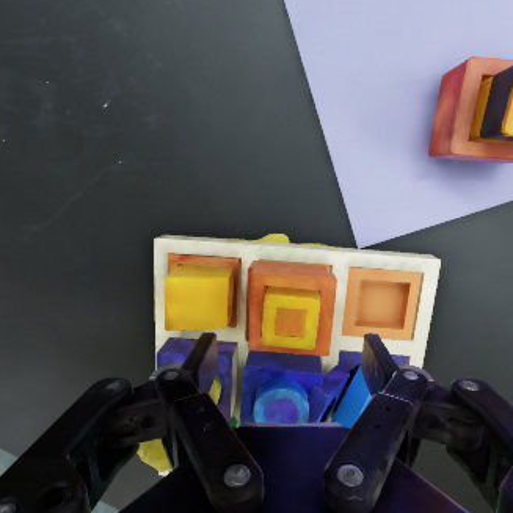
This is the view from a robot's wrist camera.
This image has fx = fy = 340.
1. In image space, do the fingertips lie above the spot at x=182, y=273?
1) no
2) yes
1
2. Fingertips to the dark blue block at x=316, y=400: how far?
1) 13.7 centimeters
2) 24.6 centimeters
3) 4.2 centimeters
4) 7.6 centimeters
4
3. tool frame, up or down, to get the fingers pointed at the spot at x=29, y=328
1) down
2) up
1
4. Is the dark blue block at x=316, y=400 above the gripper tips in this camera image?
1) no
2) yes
1
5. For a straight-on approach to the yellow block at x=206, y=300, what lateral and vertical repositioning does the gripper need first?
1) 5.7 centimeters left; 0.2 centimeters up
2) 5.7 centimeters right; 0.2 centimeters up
1
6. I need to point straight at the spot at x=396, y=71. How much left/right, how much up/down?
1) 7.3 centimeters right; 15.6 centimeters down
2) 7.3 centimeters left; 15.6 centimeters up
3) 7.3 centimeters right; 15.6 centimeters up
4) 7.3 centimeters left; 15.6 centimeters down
3
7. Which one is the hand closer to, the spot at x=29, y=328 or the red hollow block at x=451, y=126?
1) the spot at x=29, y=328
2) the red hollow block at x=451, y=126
2
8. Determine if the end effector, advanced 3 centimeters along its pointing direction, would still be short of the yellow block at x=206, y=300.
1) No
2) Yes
2
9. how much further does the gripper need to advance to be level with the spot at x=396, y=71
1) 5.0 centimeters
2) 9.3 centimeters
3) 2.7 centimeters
2
